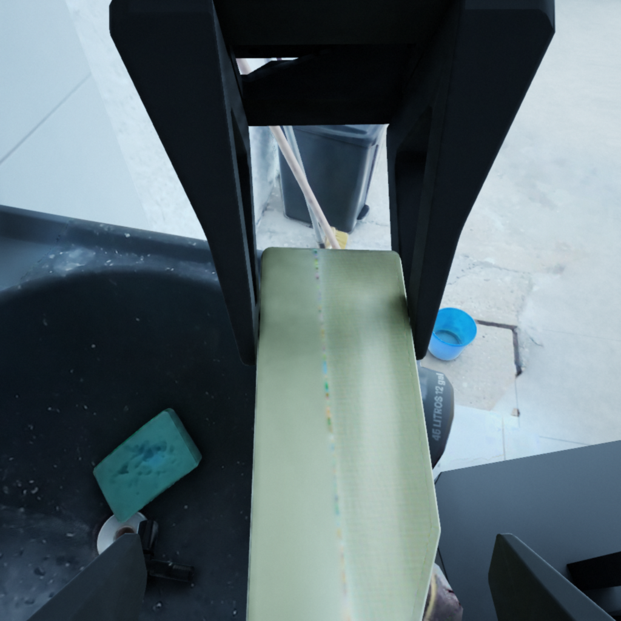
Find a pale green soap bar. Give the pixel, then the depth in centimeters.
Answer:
(338, 398), 9.7 centimeters

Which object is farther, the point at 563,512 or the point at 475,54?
the point at 563,512

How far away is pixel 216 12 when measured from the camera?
8.9 centimetres

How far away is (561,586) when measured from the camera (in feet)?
0.240

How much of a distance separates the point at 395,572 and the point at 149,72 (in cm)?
10.1

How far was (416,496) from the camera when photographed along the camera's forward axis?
0.274 ft

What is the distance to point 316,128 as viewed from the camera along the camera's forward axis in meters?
1.489

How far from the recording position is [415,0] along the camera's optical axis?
0.087 m

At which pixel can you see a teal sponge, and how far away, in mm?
(137, 485), 513 mm

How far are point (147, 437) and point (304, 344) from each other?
1.570 feet

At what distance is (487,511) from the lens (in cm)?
101.9

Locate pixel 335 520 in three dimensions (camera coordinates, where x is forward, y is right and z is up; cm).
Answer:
(8.1, 0.4, -3.8)

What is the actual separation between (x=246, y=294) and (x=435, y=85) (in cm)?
6.2

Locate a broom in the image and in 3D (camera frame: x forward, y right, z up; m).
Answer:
(307,190), at (1.243, -0.008, 0.334)

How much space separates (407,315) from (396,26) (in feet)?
0.210

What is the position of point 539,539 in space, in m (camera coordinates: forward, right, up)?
(0.986, 0.507, -0.507)

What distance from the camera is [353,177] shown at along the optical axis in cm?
161.3

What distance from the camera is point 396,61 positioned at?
0.427 ft

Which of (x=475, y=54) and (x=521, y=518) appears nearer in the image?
(x=475, y=54)

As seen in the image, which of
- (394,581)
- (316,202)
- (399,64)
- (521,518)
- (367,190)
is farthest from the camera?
(367,190)
